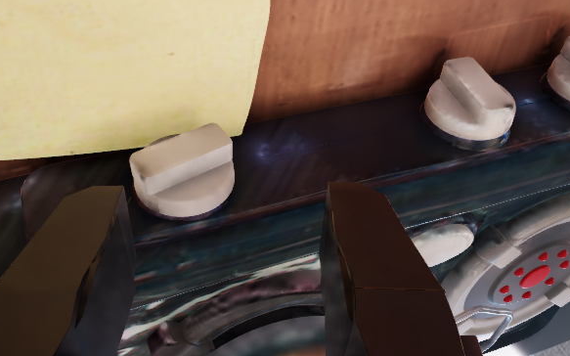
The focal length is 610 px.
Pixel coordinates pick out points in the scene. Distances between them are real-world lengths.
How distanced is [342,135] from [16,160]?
93mm

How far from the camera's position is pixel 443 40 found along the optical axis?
0.197 m

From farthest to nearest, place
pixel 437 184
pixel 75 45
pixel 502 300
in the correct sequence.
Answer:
pixel 502 300
pixel 437 184
pixel 75 45

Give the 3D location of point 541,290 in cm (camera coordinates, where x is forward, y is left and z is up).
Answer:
(25.7, -10.6, -4.7)

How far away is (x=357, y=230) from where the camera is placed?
4.34 inches

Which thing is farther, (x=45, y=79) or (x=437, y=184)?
(x=437, y=184)

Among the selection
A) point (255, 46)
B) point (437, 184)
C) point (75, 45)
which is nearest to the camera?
point (75, 45)

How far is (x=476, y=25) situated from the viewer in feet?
0.651

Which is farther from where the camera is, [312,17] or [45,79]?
[312,17]

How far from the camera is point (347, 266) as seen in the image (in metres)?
0.102

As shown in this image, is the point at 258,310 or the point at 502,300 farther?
the point at 502,300

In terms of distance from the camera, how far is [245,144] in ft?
0.577

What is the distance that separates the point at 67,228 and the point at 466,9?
14.1 centimetres

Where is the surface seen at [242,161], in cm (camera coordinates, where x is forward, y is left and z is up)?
(17.1, 1.2, 0.5)

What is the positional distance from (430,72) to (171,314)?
0.376ft

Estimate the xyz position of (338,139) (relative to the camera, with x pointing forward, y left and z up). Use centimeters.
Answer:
(18.1, -1.6, 1.1)

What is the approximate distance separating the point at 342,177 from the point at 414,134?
32mm

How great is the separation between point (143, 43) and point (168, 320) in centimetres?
7.8

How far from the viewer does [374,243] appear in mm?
107

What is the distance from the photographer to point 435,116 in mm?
184

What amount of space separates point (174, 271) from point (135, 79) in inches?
1.93

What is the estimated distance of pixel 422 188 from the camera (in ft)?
0.582

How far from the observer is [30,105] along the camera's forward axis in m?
0.143
